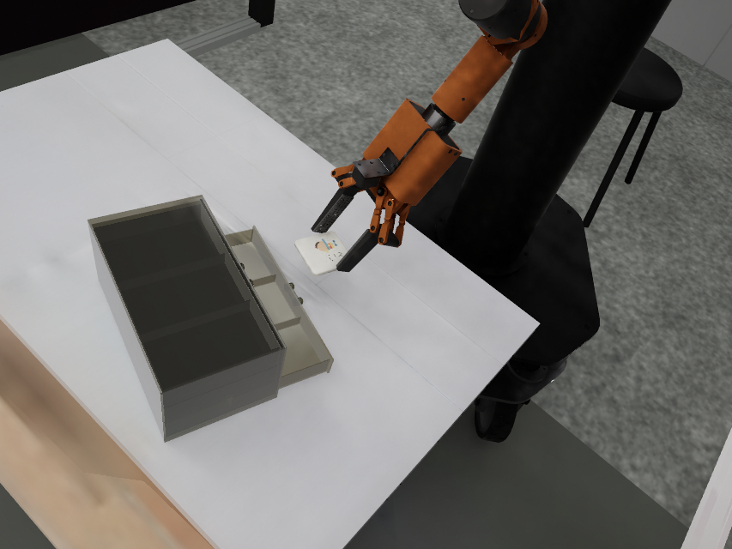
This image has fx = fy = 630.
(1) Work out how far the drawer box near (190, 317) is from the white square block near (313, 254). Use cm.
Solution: 17.9cm
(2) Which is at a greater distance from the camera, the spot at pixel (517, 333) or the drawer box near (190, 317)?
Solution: the spot at pixel (517, 333)
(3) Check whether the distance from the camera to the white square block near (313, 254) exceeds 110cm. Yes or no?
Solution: no
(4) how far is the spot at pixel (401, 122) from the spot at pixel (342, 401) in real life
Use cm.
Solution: 32.3cm
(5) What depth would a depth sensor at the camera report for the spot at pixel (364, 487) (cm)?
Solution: 66.6cm
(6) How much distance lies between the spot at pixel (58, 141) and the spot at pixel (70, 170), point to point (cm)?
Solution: 6.0cm
